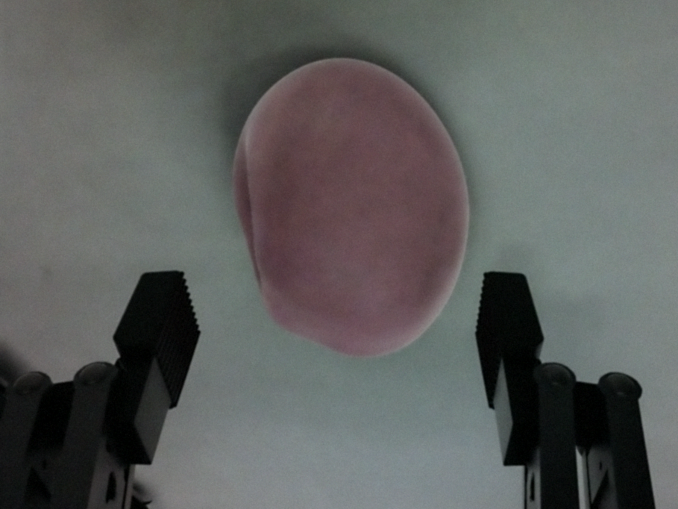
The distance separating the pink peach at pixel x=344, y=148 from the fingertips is 3 cm.
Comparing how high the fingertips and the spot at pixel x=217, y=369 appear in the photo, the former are higher.
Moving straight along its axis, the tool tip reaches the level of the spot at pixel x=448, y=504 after 4 cm.
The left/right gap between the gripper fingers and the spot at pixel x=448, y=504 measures 4 cm to the right.
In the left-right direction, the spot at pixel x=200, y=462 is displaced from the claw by 7 cm to the left.
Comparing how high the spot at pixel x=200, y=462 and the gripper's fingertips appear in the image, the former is lower.
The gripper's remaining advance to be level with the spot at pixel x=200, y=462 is 7 cm.
